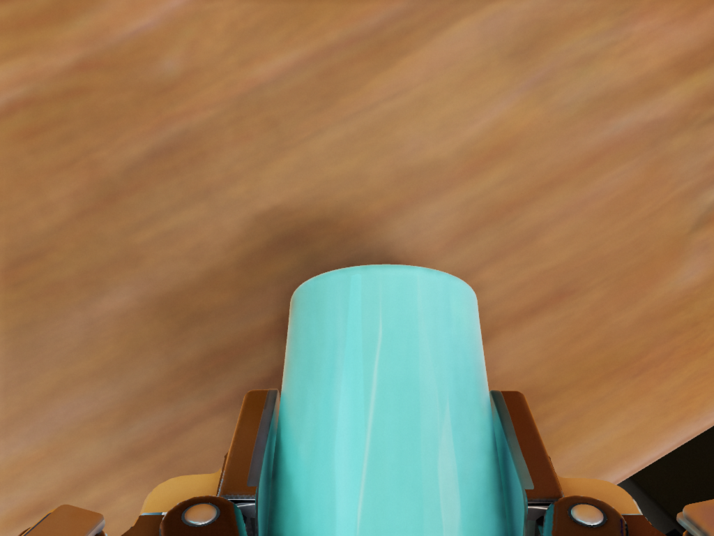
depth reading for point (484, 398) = 13.6 centimeters
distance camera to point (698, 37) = 17.5 centimeters
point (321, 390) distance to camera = 13.0 centimeters
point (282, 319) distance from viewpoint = 17.0 centimeters
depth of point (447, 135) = 16.6 centimeters
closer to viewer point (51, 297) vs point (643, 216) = Point (51, 297)
